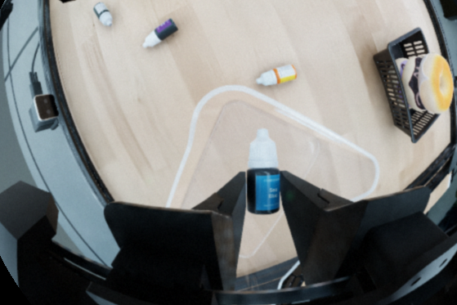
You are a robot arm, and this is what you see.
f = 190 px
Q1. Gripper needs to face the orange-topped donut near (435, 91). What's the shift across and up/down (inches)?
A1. right: 8.8 in, then up: 2.6 in

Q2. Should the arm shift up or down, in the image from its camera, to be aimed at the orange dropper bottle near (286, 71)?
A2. up

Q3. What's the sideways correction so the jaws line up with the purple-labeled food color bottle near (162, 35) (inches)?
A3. left: 4.2 in

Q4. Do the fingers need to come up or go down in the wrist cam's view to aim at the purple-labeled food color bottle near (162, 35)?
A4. up

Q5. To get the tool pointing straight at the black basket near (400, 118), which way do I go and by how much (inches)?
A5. right: 9.1 in, then up: 0.7 in

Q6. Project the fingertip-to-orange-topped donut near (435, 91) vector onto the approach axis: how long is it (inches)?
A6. 2.1 in

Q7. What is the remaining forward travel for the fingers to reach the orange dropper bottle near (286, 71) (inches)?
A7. 4.6 in

